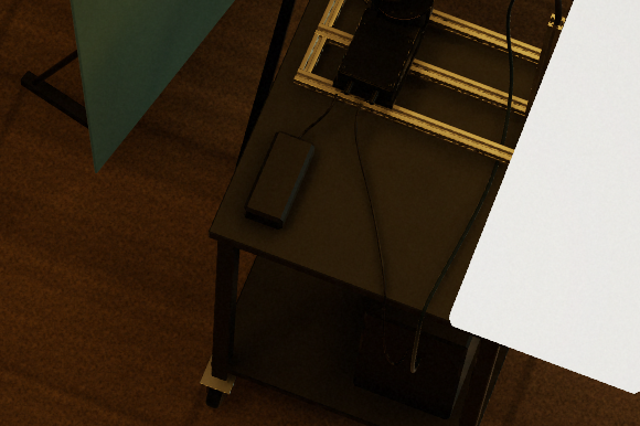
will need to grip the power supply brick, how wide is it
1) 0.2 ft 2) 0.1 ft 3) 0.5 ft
1
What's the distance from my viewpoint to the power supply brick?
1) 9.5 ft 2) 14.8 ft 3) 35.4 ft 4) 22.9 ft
2
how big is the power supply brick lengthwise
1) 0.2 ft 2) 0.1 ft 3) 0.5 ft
3
